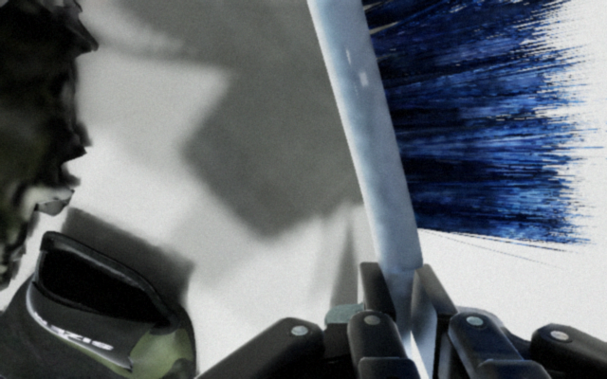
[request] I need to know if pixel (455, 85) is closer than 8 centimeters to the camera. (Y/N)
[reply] N
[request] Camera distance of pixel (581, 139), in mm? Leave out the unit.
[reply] 126
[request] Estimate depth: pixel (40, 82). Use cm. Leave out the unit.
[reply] 22.5
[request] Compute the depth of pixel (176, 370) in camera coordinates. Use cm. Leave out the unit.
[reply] 24.5
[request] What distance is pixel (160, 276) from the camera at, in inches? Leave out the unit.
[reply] 10.5
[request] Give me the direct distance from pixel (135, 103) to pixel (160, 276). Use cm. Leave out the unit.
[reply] 9.4
